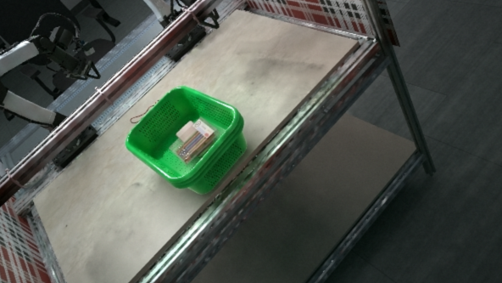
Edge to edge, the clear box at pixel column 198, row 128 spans 0.14m.
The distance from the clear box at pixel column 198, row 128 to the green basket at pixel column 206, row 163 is 0.21m.
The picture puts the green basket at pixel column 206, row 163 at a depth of 1.15m.
